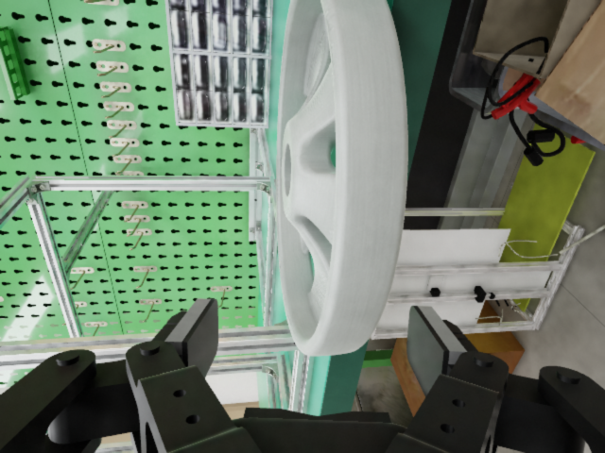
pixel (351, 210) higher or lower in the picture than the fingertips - Higher.
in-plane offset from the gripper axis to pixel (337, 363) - Right: 2.6 centimeters / down: 13.7 centimeters.
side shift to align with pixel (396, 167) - Right: 4.0 centimeters.
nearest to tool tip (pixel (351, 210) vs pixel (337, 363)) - Pixel (351, 210).
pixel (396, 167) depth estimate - 19.3 centimeters.
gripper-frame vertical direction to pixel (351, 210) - Up.
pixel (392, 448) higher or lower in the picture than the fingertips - Lower.
